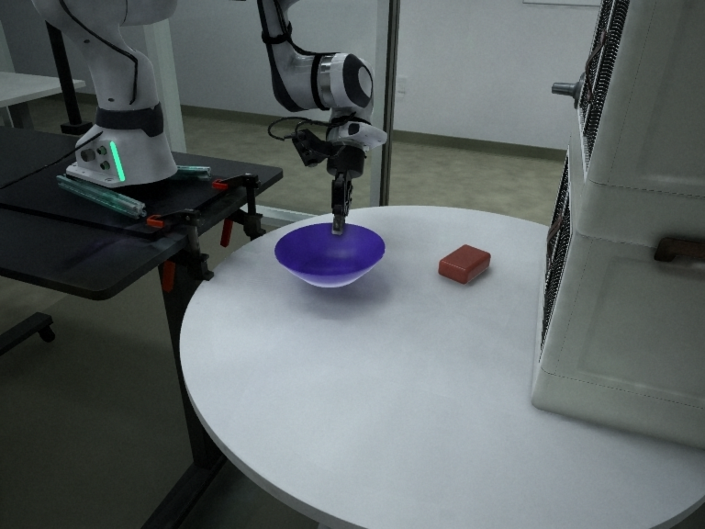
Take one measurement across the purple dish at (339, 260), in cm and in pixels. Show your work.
Real span ≈ 19.4 cm
Edge pixels: (275, 254), (383, 254)
Apparent span = 383 - 275 = 108 px
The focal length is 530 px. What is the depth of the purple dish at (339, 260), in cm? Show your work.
Distance from the camera = focal length · real span / apparent span = 530 · 19.4 / 108 = 95.2 cm
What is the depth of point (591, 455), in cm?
66.7
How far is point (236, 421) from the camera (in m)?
0.705
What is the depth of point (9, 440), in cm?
160.1
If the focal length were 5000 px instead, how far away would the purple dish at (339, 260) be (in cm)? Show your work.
Distance from the camera = focal length · real span / apparent span = 5000 · 19.4 / 108 = 898.1 cm
